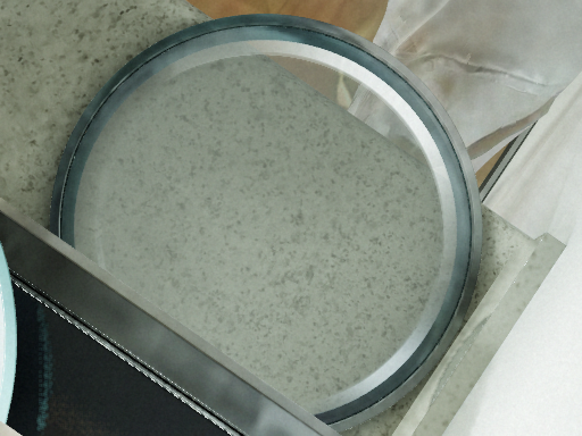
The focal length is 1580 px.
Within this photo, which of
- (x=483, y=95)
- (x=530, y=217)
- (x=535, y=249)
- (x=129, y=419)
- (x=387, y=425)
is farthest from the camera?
(x=483, y=95)

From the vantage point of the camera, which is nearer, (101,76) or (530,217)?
(101,76)

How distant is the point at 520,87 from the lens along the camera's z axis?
173.0cm

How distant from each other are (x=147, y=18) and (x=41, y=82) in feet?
0.300

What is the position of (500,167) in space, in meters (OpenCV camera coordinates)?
(0.267, -0.064, 2.018)

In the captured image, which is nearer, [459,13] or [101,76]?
[101,76]

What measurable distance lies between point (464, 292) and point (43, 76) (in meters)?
0.346

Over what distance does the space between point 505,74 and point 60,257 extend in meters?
0.967

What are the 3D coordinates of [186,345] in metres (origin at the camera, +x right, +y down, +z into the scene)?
(-0.057, 0.070, 0.866)

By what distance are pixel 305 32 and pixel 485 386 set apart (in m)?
0.309

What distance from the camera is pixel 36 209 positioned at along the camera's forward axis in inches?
45.25

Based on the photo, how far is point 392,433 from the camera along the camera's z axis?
3.766ft

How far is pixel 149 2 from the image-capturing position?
1.179 metres

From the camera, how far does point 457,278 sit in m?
1.154

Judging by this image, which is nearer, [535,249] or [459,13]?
[535,249]

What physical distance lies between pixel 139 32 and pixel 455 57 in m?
0.707

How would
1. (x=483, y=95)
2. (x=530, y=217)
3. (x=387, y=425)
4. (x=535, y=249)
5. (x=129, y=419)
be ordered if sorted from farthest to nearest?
(x=483, y=95) → (x=530, y=217) → (x=387, y=425) → (x=535, y=249) → (x=129, y=419)

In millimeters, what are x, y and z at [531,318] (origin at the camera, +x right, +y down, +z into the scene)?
(154, 65, 1016)

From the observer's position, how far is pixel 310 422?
0.871m

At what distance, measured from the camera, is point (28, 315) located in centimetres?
86.1

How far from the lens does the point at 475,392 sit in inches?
40.71

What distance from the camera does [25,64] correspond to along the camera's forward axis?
1.164 meters

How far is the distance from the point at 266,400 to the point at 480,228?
13.17 inches
